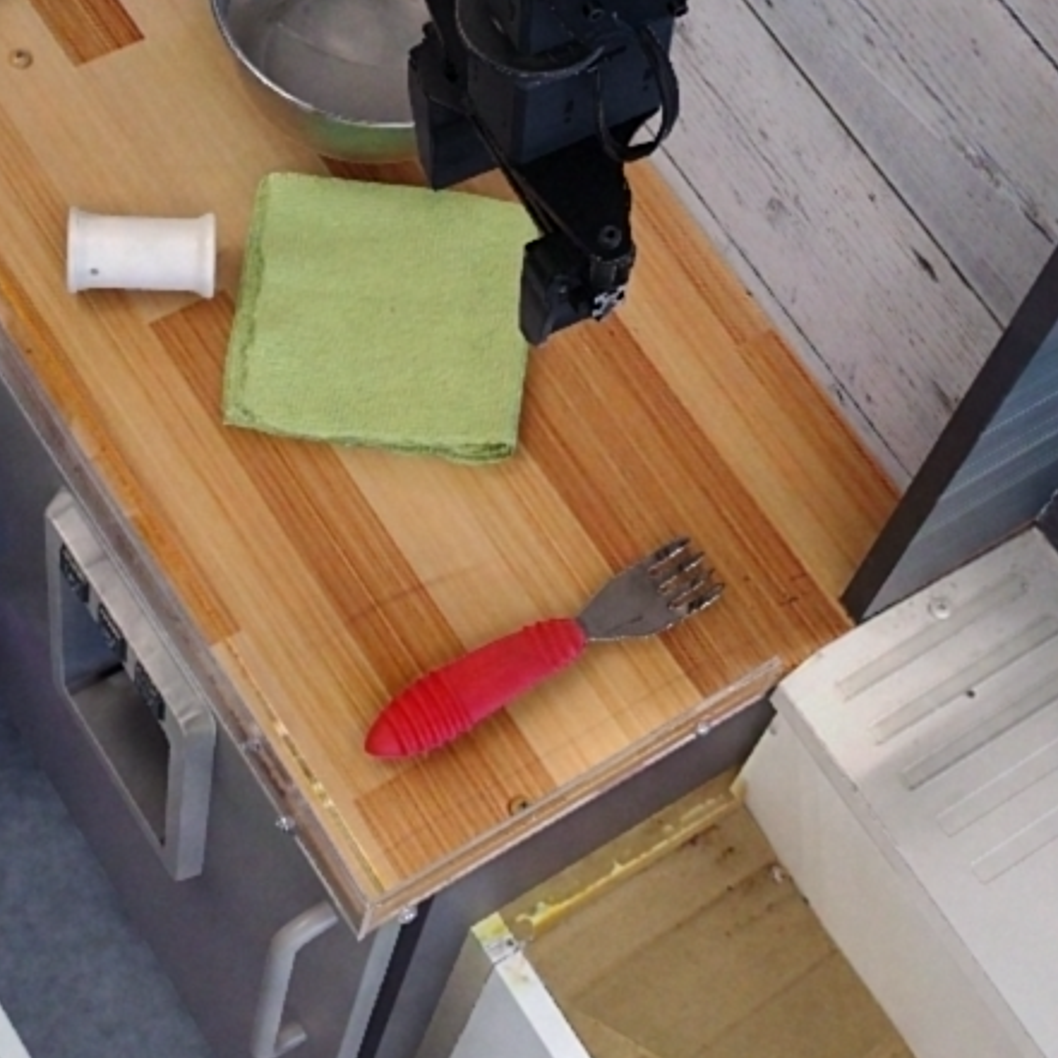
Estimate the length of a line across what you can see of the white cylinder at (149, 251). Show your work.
Real size ≈ 5.1 cm
Opposite edges: (67, 249), (215, 254)
Apparent size = √((215 - 67)² + (254 - 249)²) = 148 px
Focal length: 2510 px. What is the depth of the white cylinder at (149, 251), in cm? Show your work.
Distance = focal length × real size / apparent size = 2510 × 5.1 / 148 = 86.5 cm
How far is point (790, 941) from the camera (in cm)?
94.9
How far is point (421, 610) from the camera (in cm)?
85.6
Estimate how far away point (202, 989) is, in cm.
124.1
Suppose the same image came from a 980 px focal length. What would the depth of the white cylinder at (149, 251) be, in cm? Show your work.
Distance = focal length × real size / apparent size = 980 × 5.1 / 148 = 33.8 cm
